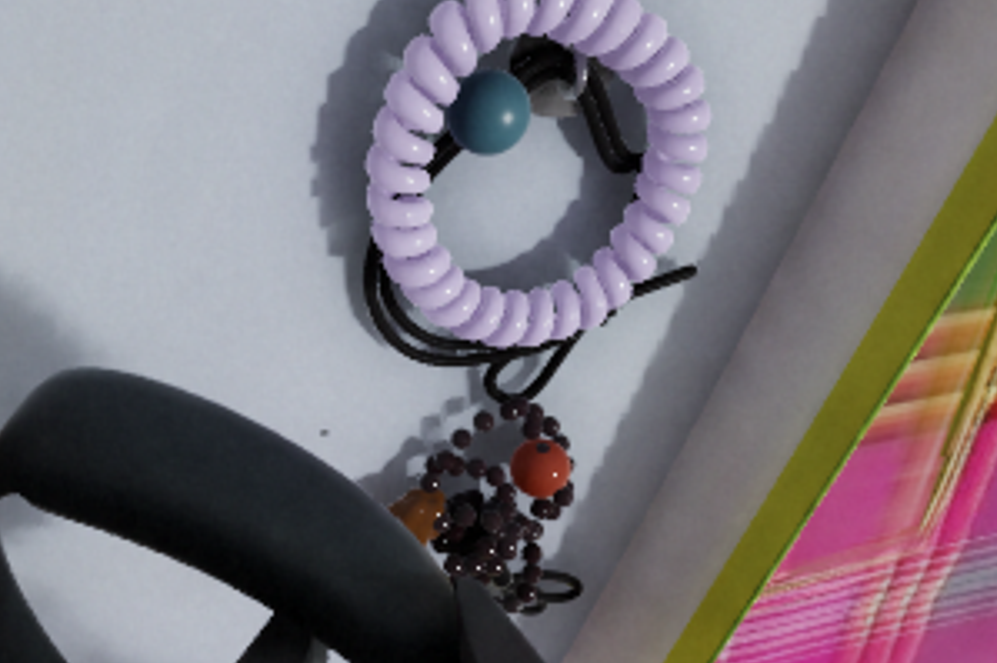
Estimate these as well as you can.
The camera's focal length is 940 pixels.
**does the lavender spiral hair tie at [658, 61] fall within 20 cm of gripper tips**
yes

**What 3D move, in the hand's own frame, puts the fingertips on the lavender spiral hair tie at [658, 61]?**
right 38 mm, up 56 mm, forward 50 mm

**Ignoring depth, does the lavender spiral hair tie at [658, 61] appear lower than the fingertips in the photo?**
no

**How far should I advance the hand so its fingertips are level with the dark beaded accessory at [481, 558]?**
49 mm

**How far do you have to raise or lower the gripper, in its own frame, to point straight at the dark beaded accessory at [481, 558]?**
down 31 mm

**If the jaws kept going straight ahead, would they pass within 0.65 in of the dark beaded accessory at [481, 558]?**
no

